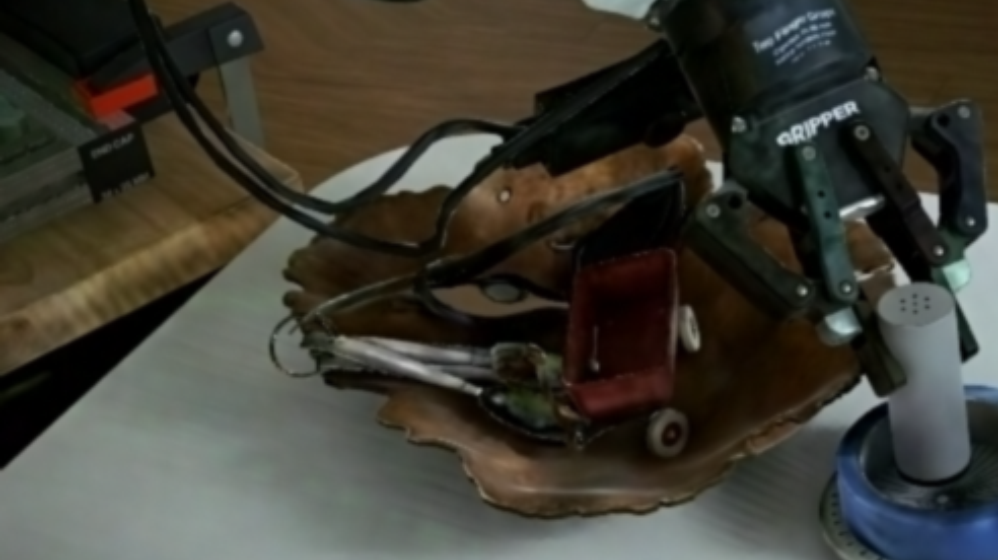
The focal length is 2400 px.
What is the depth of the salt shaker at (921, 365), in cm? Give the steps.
True span ≈ 8.5 cm
Endpoints: (912, 282), (934, 480)
Span in pixels = sqrt((934 - 912)^2 + (480 - 282)^2) = 199 px
Depth = focal length * true span / span in pixels = 2400 * 8.5 / 199 = 102.5 cm
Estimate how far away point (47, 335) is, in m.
1.252
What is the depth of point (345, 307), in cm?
112.3
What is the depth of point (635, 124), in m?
1.059
